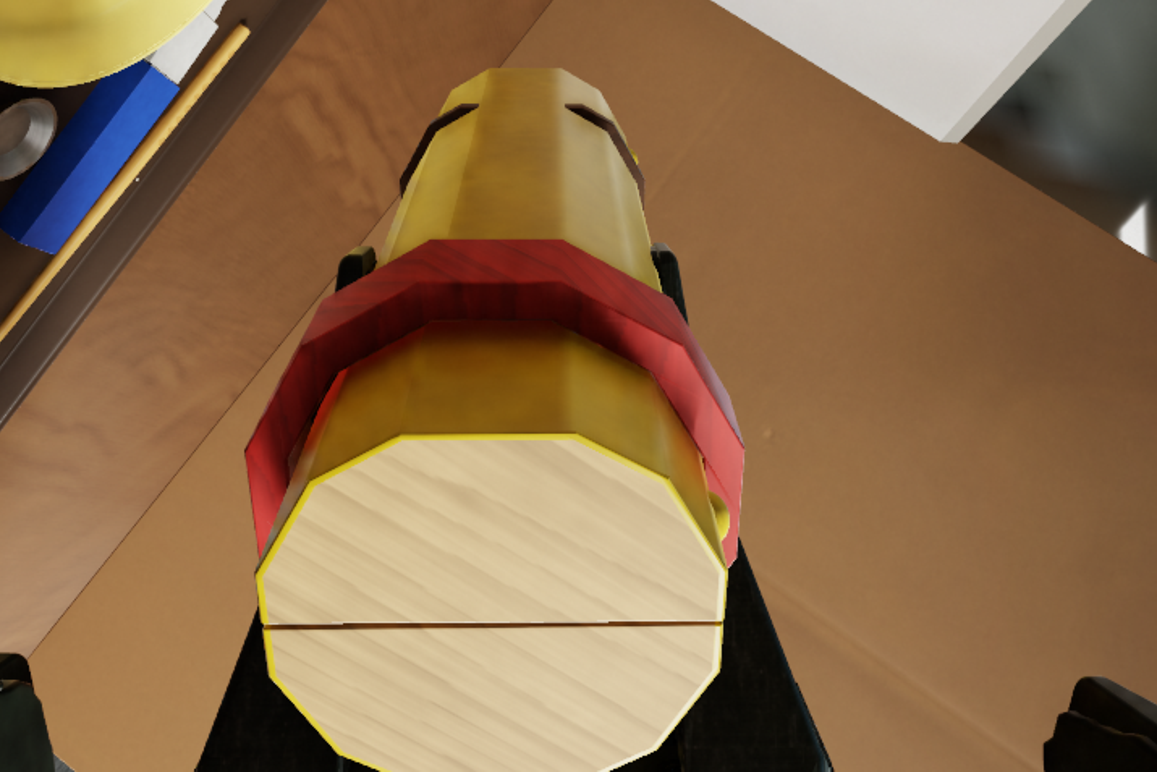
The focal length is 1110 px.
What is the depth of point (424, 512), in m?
0.096
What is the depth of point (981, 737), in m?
0.818
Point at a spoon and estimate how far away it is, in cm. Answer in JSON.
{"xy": [36, 125], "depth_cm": 46.1}
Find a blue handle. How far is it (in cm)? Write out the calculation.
Location: (67, 167)
Edge pixels: (21, 242), (153, 66)
Size in the image = √((153 - 21)² + (242 - 66)²) = 220 px
Actual size ≈ 9.6 cm
Distance = focal length × actual size / size in the image = 1110 × 9.6 / 220 = 48.4 cm
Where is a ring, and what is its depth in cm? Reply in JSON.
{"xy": [586, 298], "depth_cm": 10.8}
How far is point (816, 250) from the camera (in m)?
0.914
